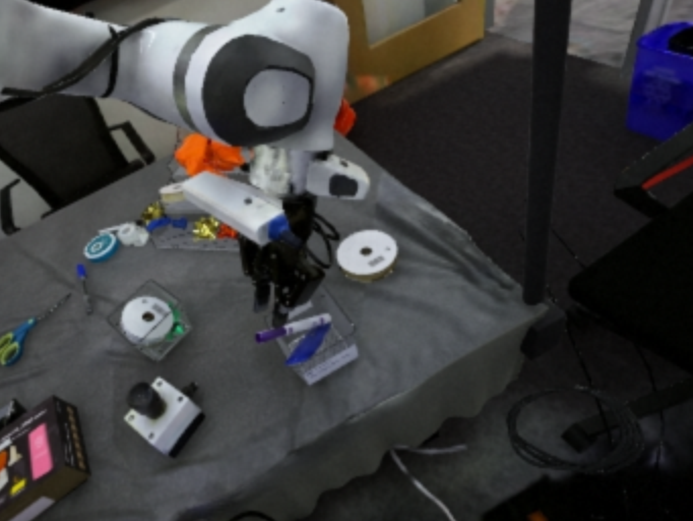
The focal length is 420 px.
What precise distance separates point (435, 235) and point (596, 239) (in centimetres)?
108.8

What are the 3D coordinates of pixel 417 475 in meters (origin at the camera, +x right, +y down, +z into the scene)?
(0.164, 0.568, 1.177)

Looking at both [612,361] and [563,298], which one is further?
[563,298]

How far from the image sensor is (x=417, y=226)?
0.764 meters

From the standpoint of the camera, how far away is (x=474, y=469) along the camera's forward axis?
3.845ft

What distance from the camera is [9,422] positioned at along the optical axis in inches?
22.07

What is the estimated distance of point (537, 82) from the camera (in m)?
0.414

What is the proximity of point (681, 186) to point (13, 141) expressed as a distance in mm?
2439

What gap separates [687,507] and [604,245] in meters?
0.779

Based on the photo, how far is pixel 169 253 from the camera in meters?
0.845

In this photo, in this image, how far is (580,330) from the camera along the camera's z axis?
138.6cm

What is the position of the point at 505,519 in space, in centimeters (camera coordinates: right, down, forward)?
(35.1, 61.4, 109.2)

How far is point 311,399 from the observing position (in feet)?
1.919

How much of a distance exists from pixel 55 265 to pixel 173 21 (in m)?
0.781

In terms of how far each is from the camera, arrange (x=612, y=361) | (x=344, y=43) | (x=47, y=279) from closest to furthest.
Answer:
1. (x=344, y=43)
2. (x=47, y=279)
3. (x=612, y=361)

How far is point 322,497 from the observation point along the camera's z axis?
3.821 ft

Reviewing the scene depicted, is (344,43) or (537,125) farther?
(537,125)
